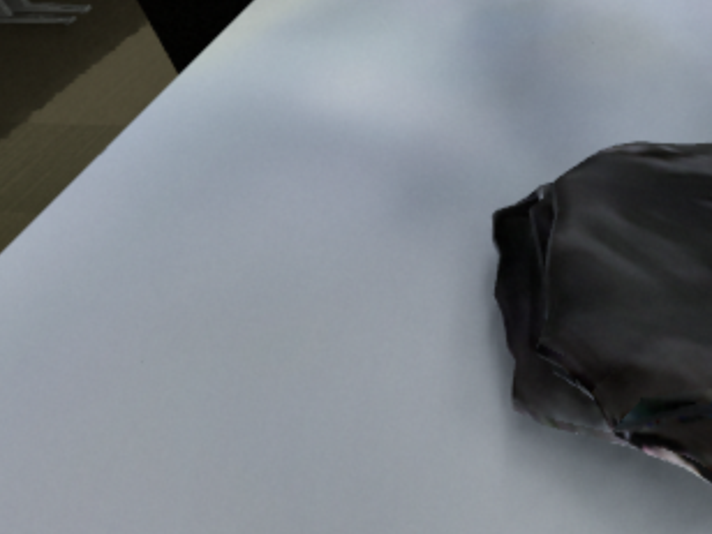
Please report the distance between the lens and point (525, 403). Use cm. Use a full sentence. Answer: From where the picture was taken, point (525, 403) is about 17 cm away.
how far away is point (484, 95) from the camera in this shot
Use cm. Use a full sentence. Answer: Seen from the camera, point (484, 95) lies at a depth of 39 cm.
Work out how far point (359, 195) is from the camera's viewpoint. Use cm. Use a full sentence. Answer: As far as I can tell, point (359, 195) is 33 cm from the camera.
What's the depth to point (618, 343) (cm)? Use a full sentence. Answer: From where the picture was taken, point (618, 343) is about 13 cm away.
